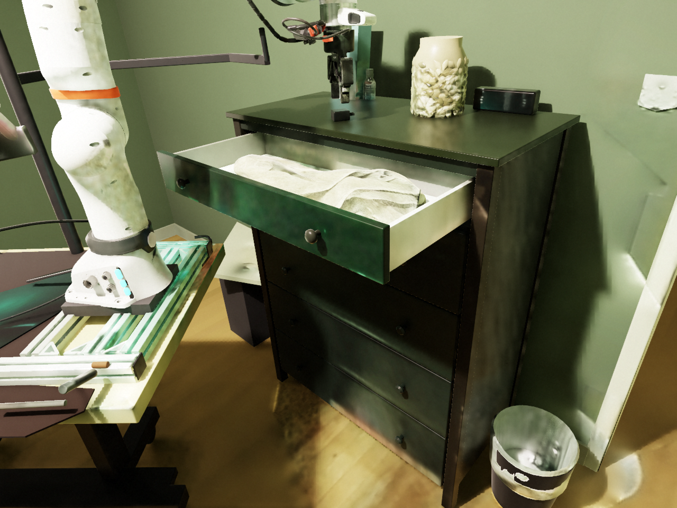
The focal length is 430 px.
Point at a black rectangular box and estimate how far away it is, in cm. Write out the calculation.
Pixel: (484, 102)
Edges: (473, 96), (538, 103)
Size in the image = √((538 - 473)² + (103 - 96)²) = 65 px
True size ≈ 16.0 cm
Distance from the camera = focal length · true size / size in the image = 430 · 16.0 / 65 = 105.8 cm
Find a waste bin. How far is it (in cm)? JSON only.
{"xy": [548, 450], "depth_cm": 133.9}
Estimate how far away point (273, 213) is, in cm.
85.5
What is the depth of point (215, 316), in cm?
227.5
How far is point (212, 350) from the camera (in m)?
2.037
